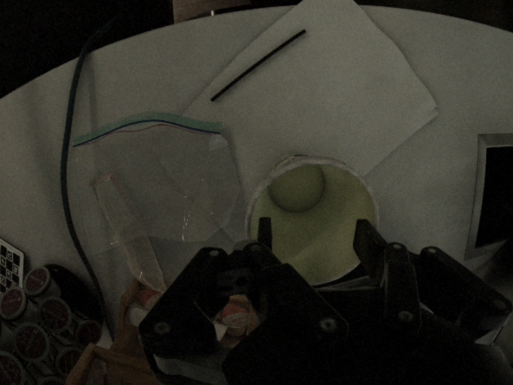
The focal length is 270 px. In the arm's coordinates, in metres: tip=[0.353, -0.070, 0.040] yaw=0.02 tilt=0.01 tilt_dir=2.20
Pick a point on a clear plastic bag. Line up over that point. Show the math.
Clear plastic bag: at (123, 160)
Where the gripper would land: (296, 187)
Error right in the picture: about -0.182 m
Error up in the picture: about 0.027 m
Picture right, in the arm's axes = (cos(yaw), sin(yaw)) = (cos(0.02), sin(0.02)) = (1.000, 0.020)
Picture up, in the arm's axes = (-sin(yaw), cos(yaw)) = (-0.020, 1.000)
Move = error right * picture right + error up * picture up = -0.182 * (1.000, 0.020) + 0.027 * (-0.020, 1.000) = (-0.183, 0.023) m
Target = tip + move = (0.353, -0.070) + (-0.183, 0.023) = (0.170, -0.047) m
Length of the move = sqrt((-0.183)^2 + 0.023^2) = 0.184 m
Lined up before the move (within 0.02 m)? 0.184 >= 0.02, so no
